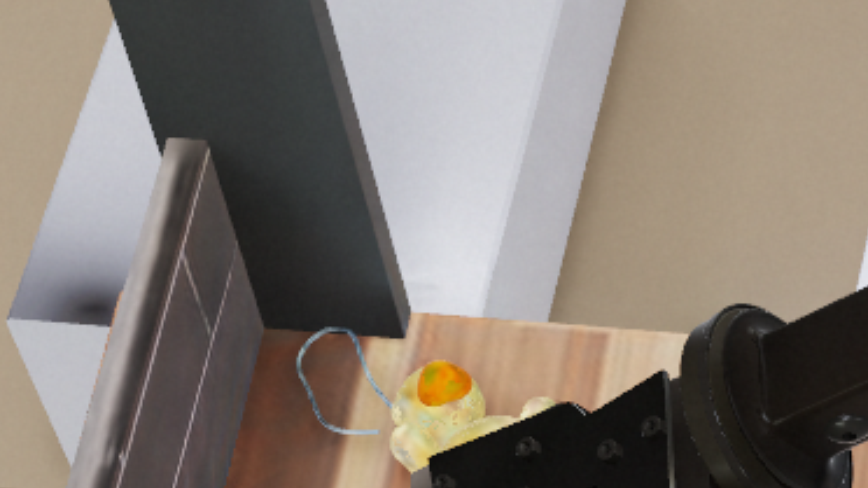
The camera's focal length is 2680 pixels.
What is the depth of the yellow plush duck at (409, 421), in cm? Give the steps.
Actual size ≈ 3.1 cm
Opposite edges: (396, 459), (432, 362)
Size in the image = sqrt((432 - 396)^2 + (459 - 362)^2) = 103 px
Distance = focal length * actual size / size in the image = 2680 * 3.1 / 103 = 80.7 cm
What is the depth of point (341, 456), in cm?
84.1
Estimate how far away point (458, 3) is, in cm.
95.0
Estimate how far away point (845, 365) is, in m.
0.504
